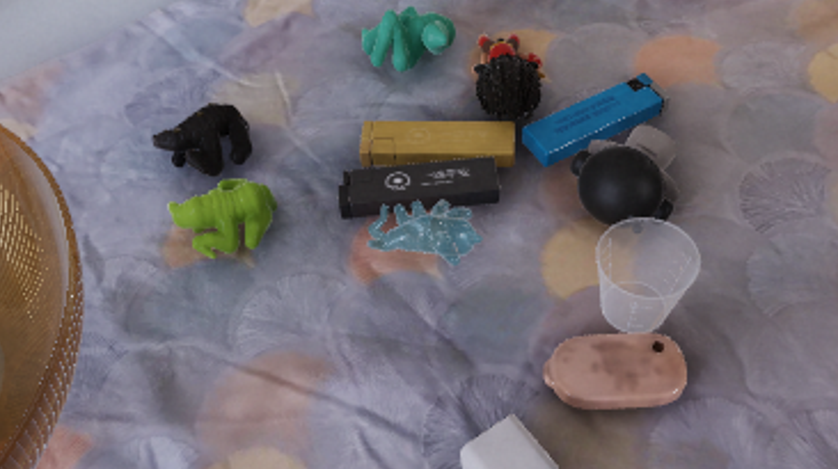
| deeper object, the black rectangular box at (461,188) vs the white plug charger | the black rectangular box |
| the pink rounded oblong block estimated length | 6 centimeters |
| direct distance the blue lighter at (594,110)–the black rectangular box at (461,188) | 9 centimeters |
